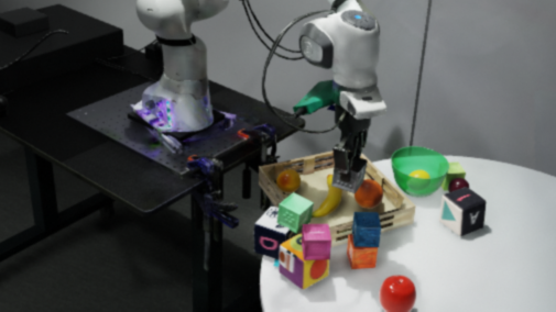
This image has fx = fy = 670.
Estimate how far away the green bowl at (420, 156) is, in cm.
173.3
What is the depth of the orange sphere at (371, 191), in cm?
166.3
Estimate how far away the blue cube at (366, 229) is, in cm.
143.6
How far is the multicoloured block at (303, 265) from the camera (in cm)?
139.0
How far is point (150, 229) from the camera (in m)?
2.680
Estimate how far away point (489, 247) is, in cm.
156.5
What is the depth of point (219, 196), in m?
1.677
